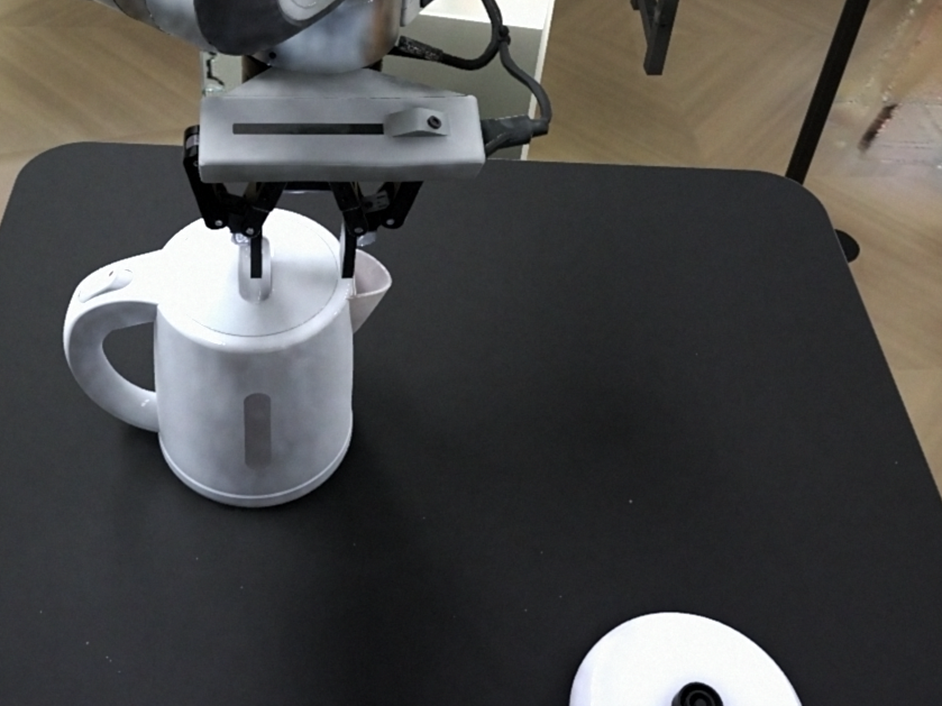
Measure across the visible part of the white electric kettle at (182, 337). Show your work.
Actual span ≈ 18.3 cm
Edge pixels: (68, 308), (352, 382)
Span in pixels = √((352 - 68)² + (382 - 308)²) = 293 px
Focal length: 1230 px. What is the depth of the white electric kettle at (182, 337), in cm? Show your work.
Distance from the camera = focal length · actual span / span in pixels = 1230 · 18.3 / 293 = 76.8 cm
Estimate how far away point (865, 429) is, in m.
0.90
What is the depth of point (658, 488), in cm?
84.4
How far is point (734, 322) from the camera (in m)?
0.97
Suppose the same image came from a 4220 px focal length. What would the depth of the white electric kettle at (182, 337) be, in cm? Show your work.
Distance from the camera = focal length · actual span / span in pixels = 4220 · 18.3 / 293 = 263.6 cm
